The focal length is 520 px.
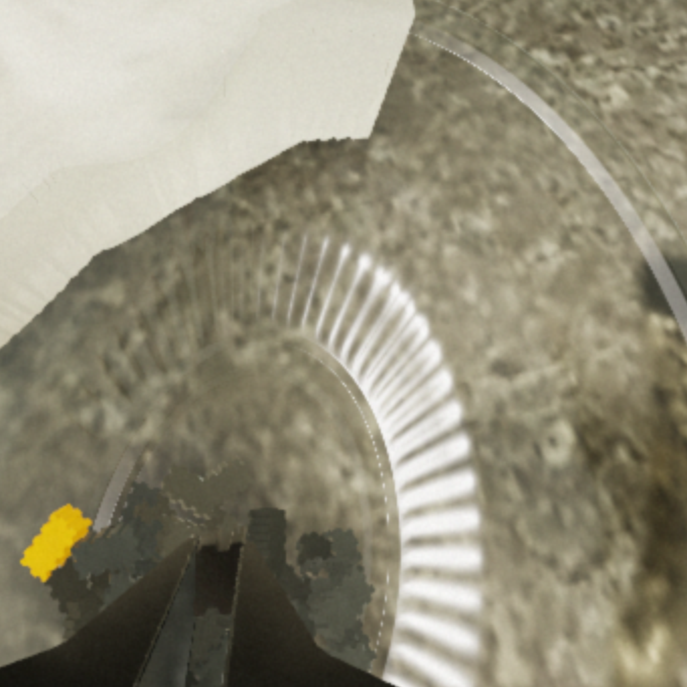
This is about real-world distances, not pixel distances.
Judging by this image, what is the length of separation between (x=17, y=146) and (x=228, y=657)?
97 mm

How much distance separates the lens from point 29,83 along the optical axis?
77mm

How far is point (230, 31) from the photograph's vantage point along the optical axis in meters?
0.101

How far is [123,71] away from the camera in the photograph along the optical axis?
0.295 feet

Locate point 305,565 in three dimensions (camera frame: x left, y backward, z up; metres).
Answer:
(0.011, -0.129, -0.048)

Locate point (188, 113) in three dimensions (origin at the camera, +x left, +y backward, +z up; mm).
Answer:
(38, -112, 56)

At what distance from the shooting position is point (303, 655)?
1.63 inches

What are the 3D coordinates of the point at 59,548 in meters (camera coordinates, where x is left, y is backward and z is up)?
(0.063, -0.112, -0.043)

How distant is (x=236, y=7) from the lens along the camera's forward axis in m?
0.095

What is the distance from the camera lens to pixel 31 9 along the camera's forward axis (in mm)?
70

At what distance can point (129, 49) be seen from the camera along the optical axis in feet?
0.292

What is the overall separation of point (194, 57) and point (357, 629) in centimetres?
13.1

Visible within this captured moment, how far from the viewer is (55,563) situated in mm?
113

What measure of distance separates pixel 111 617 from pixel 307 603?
0.094 metres

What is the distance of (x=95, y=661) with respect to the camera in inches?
1.50

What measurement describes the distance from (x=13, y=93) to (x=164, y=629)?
86mm

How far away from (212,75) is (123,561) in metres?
0.109
